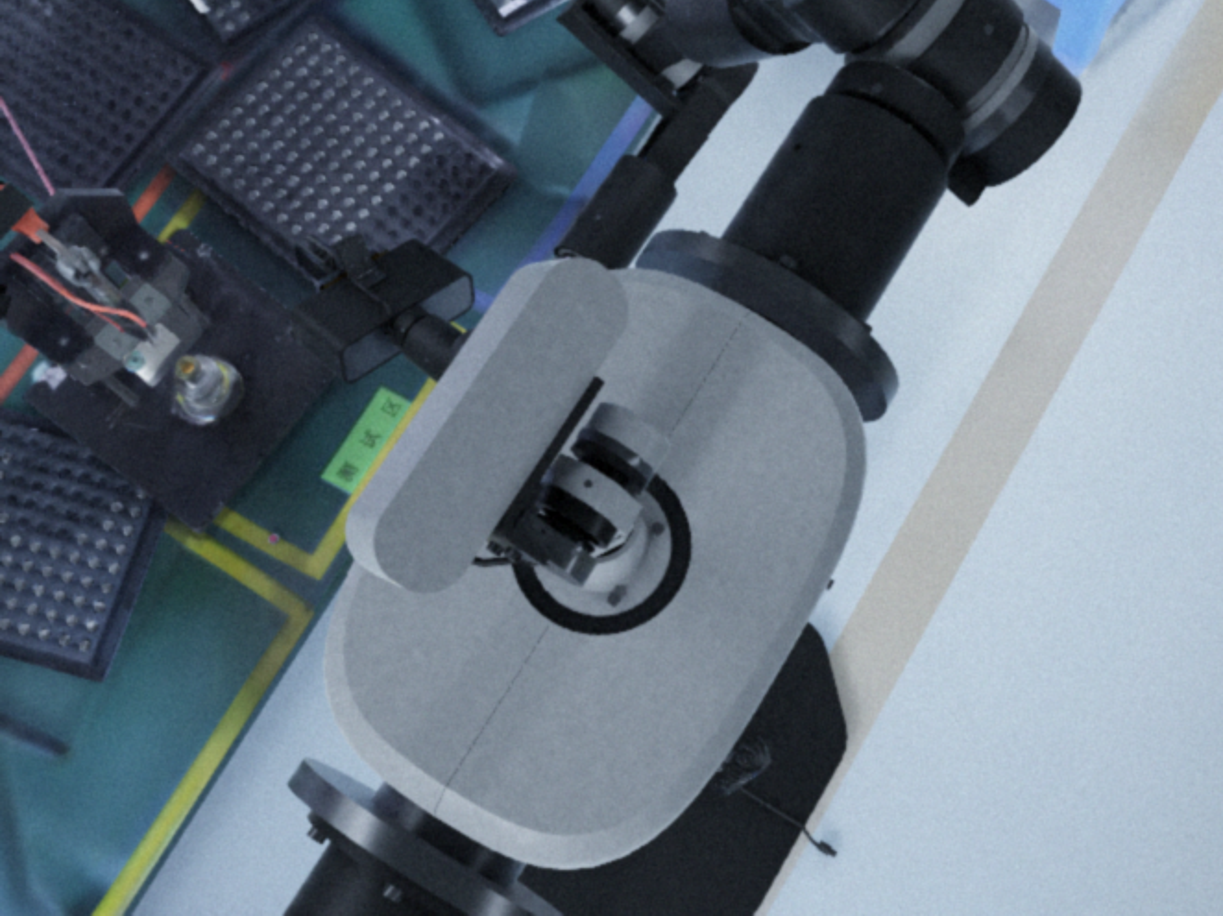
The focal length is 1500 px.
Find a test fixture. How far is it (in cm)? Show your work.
Location: (205, 349)
Edge pixels: (70, 434), (214, 251)
Size in pixels = √((214 − 70)² + (434 − 251)²) = 233 px
Physical size ≈ 21.8 cm
Distance from the camera = focal length × physical size ÷ size in pixels = 1500 × 21.8 ÷ 233 = 140.3 cm
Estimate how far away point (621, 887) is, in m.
2.01
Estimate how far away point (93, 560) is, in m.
1.39
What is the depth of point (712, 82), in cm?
129.2
